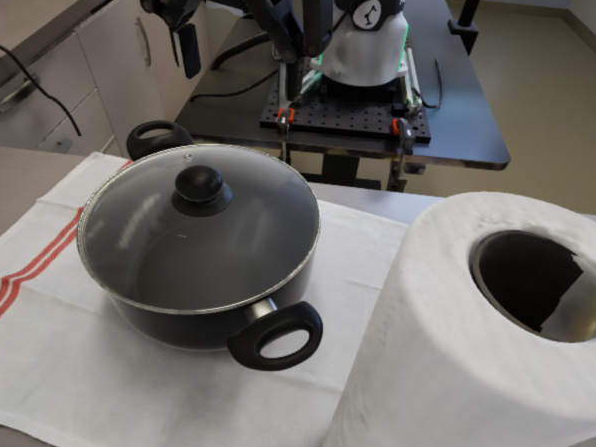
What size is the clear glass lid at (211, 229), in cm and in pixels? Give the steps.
Physical size: about 24.2 cm
Edges: (77, 229), (321, 229)
Size in pixels = 321 - 77 = 244 px
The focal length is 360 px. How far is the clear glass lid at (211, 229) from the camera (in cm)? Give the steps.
Distance = focal length * physical size / size in pixels = 360 * 24.2 / 244 = 35.7 cm
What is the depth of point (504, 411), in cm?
9.7
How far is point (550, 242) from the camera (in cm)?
13.0
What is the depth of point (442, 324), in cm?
10.4
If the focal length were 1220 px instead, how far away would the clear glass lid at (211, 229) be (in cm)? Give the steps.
Distance = focal length * physical size / size in pixels = 1220 * 24.2 / 244 = 121.0 cm
